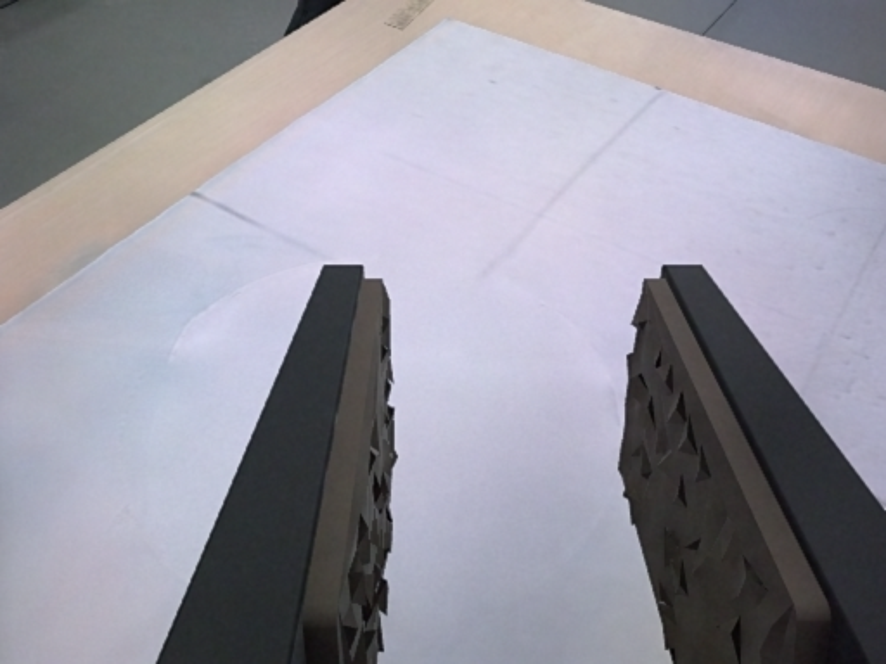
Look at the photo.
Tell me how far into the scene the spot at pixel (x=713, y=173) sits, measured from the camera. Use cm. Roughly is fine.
Its depth is about 41 cm.
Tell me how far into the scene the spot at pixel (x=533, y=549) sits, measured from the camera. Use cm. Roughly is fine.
Its depth is about 27 cm.
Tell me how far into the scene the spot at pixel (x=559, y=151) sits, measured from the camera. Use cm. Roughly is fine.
Its depth is about 42 cm.
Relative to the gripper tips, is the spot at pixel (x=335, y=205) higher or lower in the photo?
In the photo, the spot at pixel (x=335, y=205) appears higher than the gripper tips.
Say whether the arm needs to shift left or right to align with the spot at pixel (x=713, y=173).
From what I can see, right.
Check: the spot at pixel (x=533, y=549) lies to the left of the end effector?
No
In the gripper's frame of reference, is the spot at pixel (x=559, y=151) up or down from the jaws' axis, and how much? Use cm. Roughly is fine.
It's 8 cm down in the gripper's frame.
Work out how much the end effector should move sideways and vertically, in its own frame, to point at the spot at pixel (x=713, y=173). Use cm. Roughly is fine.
Aligning the claw with the spot at pixel (x=713, y=173) in the gripper's own frame takes 12 cm right and 8 cm down.
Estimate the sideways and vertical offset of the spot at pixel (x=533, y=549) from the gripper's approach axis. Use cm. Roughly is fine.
The gripper should go 2 cm right and 14 cm down.
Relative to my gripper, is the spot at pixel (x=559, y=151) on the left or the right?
The answer is right.
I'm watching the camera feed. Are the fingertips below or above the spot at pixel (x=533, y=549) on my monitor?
The fingertips appear above the spot at pixel (x=533, y=549) in the picture.
